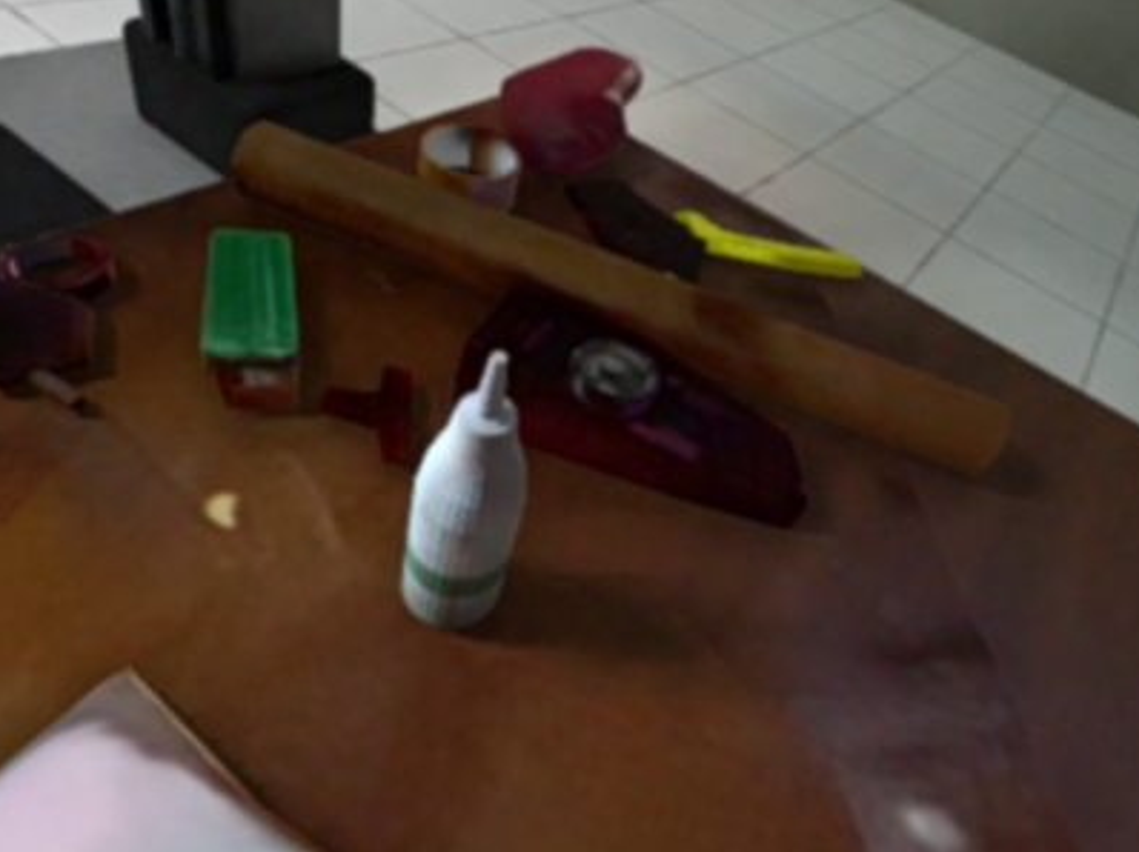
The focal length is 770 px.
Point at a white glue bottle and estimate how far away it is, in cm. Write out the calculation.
Location: (473, 481)
Edges: (409, 517), (514, 535)
Apparent size = √((514 - 409)² + (535 - 517)²) = 107 px
Real size ≈ 2.4 cm
Distance from the camera = focal length · real size / apparent size = 770 · 2.4 / 107 = 17.3 cm
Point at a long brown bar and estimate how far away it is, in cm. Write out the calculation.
Location: (281, 175)
Edges: (235, 151), (1004, 445)
Apparent size = √((1004 - 235)² + (445 - 151)²) = 823 px
Real size ≈ 29.3 cm
Distance from the camera = focal length · real size / apparent size = 770 · 29.3 / 823 = 27.4 cm
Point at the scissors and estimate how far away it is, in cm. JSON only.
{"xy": [7, 330], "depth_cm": 21.3}
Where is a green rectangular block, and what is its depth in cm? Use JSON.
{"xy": [238, 270], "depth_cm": 24.9}
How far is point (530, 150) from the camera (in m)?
0.34
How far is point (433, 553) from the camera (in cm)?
17.2
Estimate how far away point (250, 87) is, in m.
0.59
